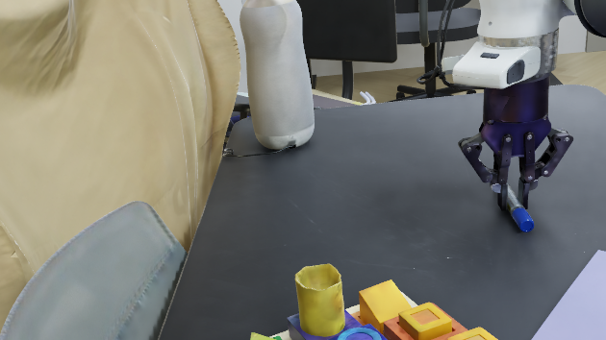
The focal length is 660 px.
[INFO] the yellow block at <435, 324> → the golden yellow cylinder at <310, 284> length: 12.1 centimetres.
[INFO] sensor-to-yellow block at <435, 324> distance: 57.3 centimetres.
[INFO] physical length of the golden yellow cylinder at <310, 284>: 6.7 centimetres.
